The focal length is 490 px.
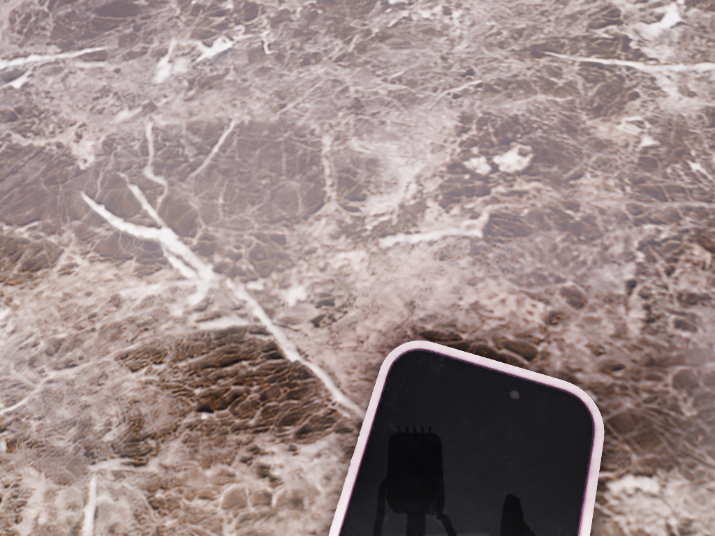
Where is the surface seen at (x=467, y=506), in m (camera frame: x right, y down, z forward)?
(0.035, 0.076, 0.157)

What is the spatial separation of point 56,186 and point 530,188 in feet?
0.705

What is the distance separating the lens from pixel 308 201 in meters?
0.216

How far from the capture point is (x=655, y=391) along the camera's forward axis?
0.575 ft

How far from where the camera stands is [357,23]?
0.250 m

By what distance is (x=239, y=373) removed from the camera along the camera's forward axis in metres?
0.191

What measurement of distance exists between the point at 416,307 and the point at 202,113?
0.140m

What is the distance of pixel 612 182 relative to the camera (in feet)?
0.675

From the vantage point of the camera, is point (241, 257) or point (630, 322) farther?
point (241, 257)

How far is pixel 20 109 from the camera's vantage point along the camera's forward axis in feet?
0.820

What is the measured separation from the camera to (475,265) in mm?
198

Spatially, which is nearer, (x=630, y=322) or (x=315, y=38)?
(x=630, y=322)

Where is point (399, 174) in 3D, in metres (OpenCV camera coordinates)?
(0.019, -0.041, 0.217)

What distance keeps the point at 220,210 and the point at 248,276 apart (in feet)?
0.116

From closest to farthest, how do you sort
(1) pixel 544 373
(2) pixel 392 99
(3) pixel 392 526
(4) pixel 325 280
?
(3) pixel 392 526
(1) pixel 544 373
(4) pixel 325 280
(2) pixel 392 99

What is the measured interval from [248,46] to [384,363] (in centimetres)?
17.7

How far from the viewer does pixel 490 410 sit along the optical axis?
0.166 meters
